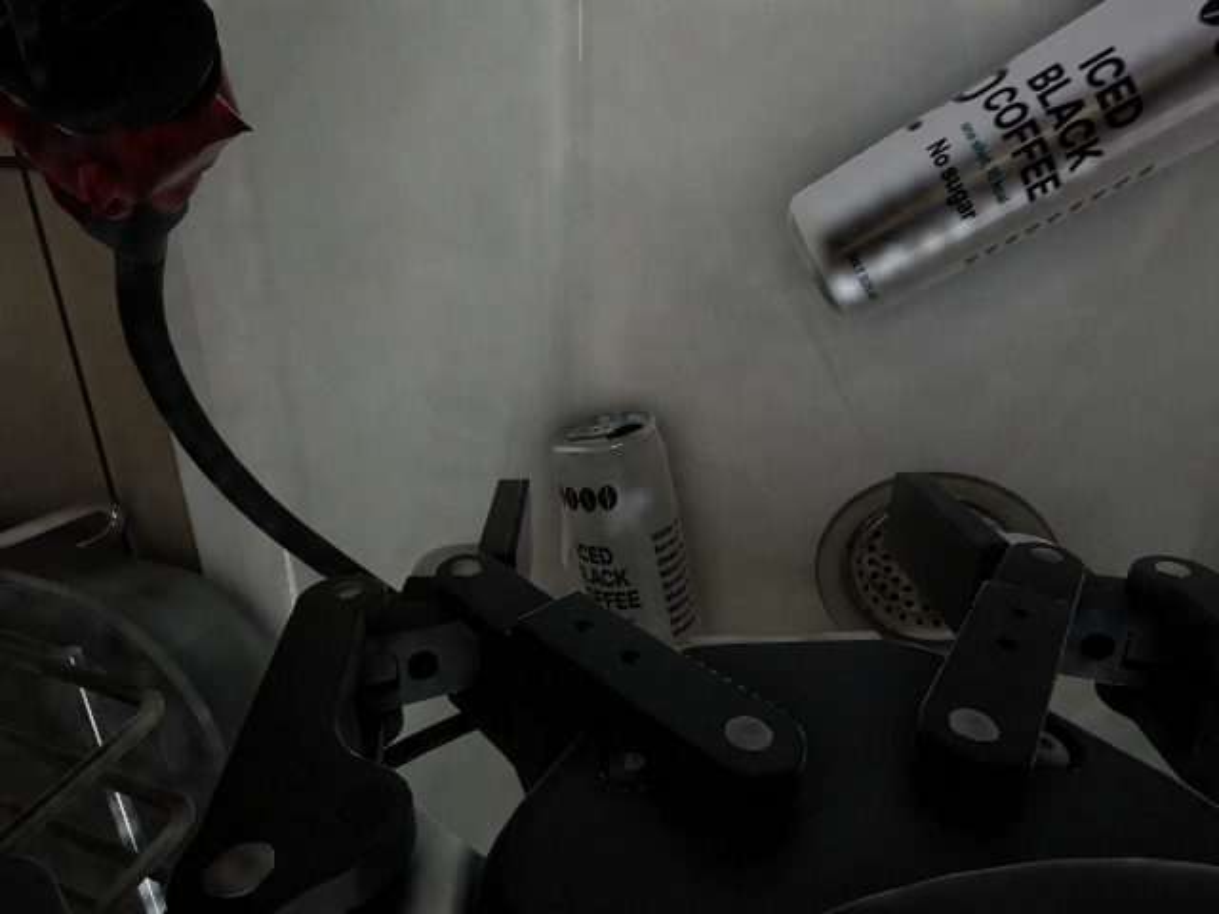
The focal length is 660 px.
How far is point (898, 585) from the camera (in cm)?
35.7
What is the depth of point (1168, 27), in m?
0.193
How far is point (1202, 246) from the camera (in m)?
0.253
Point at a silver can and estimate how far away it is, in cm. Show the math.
Location: (892, 216)
Edges: (983, 76), (1056, 220)
Span in pixels = √((1056 - 983)² + (220 - 76)²) = 161 px
Actual span ≈ 5.5 cm
Depth = focal length × actual span / span in pixels = 660 × 5.5 / 161 = 22.5 cm
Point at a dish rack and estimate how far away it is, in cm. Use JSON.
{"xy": [16, 886], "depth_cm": 10.5}
